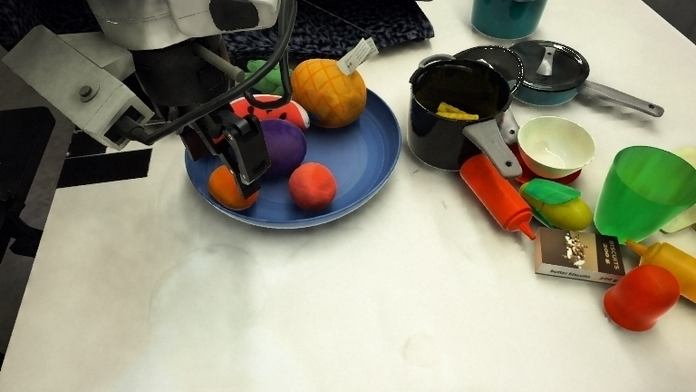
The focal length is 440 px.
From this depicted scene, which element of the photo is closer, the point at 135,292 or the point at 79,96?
the point at 79,96

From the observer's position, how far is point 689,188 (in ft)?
1.366

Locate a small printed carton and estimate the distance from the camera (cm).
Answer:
(590,265), 42.0 cm

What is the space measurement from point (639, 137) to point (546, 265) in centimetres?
25.8

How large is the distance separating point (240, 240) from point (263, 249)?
0.095ft

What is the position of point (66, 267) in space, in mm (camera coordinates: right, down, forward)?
(-291, 74, 458)

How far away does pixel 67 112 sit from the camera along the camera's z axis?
0.884ft

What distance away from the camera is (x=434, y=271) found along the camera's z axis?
0.443m

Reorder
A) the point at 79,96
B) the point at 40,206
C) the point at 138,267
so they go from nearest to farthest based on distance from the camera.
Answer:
the point at 79,96, the point at 138,267, the point at 40,206

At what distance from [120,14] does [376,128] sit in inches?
13.18

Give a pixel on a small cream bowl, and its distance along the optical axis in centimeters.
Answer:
(555,136), 52.8 centimeters

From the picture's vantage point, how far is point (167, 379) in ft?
1.261

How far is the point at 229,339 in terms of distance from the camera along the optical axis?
1.329 feet

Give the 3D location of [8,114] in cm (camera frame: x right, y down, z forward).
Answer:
(-52.1, -12.4, 68.0)

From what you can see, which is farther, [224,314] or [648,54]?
[648,54]

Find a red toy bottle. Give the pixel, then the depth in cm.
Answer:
(497, 202), 45.9 cm

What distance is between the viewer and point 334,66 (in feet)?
1.699

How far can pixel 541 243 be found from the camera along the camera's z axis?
0.437 metres

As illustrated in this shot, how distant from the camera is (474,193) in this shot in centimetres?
50.5

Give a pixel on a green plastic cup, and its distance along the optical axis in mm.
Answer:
(632, 182), 461 mm

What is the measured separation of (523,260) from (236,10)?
1.149 feet

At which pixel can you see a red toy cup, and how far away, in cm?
(628, 303), 38.1 cm

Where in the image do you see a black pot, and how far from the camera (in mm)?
[474, 89], 550 mm
